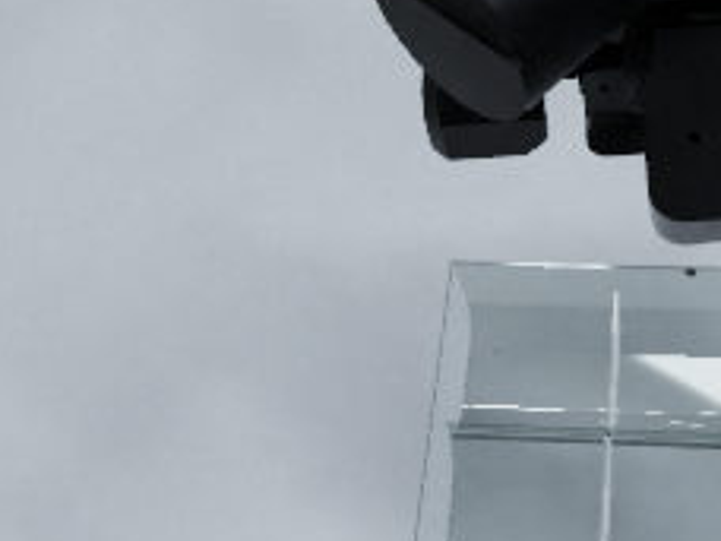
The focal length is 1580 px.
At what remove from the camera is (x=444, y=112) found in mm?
492

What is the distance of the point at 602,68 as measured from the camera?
50.5 cm

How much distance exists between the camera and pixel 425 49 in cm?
40.8

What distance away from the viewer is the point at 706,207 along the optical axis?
434 mm
